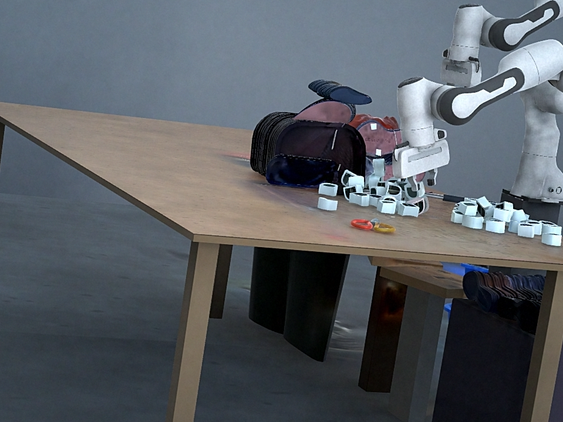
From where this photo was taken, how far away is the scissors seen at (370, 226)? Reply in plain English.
Roughly 12.7 ft from the viewpoint.
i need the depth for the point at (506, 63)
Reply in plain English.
Close to 14.0 ft.
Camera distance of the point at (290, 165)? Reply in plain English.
Roughly 14.7 ft from the viewpoint.
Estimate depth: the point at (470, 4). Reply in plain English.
Around 16.1 ft.
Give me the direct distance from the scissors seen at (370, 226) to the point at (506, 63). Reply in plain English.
Roughly 2.3 ft.
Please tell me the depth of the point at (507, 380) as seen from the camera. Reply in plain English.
Estimated at 14.2 ft.
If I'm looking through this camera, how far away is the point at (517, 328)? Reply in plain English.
Maybe 14.2 ft.
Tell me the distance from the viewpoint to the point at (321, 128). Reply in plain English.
Its depth is about 14.9 ft.
